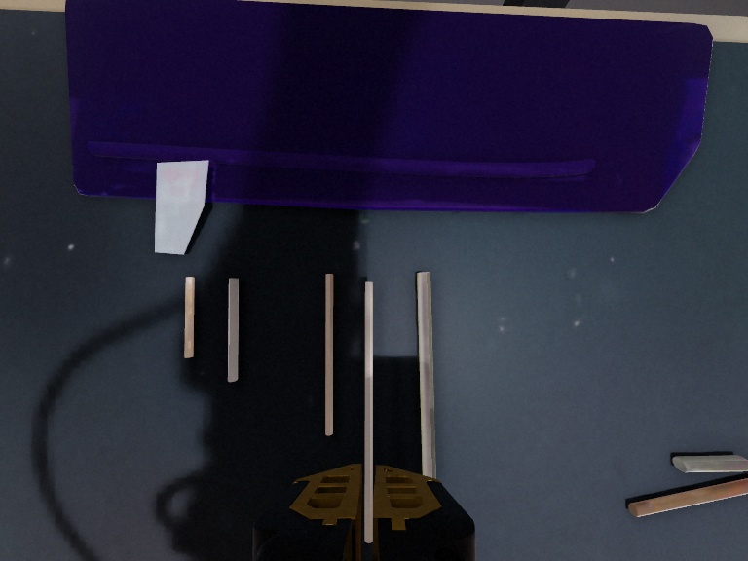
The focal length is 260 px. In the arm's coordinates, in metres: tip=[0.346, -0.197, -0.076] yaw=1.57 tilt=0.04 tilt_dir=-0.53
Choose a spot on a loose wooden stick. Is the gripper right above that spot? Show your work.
Loose wooden stick: at (429, 448)
Spot straight below the gripper: (370, 453)
Gap right in the image ≈ 0.032 m
Gap up in the image ≈ 0.008 m
Image right, in the arm's axes = (cos(yaw), sin(yaw)) = (cos(1.57), sin(1.57)) = (0.001, 1.000)
Image up, in the arm's axes = (-sin(yaw), cos(yaw)) = (-1.000, 0.001)
Move = gap right × image right + gap up × image up = 0.032 × (0.001, 1.000) + 0.008 × (-1.000, 0.001) = (-0.008, 0.032) m
Target = tip + move = (0.346, -0.197) + (-0.008, 0.032) = (0.338, -0.165) m
Length of the move = √((-0.008)² + 0.032²) = 0.033 m
Lined up (within 0.02 m)? 0.033 ≥ 0.02, so no
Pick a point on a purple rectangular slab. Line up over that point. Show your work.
Purple rectangular slab: at (620, 104)
Spot straight below the gripper: (370, 453)
Gap right in the image ≈ 0.139 m
Gap up in the image ≈ 0.195 m
Image right, in the arm's axes = (cos(yaw), sin(yaw)) = (cos(1.57), sin(1.57)) = (0.001, 1.000)
Image up, in the arm's axes = (-sin(yaw), cos(yaw)) = (-1.000, 0.001)
Move = gap right × image right + gap up × image up = 0.139 × (0.001, 1.000) + 0.195 × (-1.000, 0.001) = (-0.195, 0.139) m
Target = tip + move = (0.346, -0.197) + (-0.195, 0.139) = (0.151, -0.058) m
Length of the move = √((-0.195)² + 0.139²) = 0.239 m
Lined up before moving (within 0.02 m)? 0.239 ≥ 0.02, so no
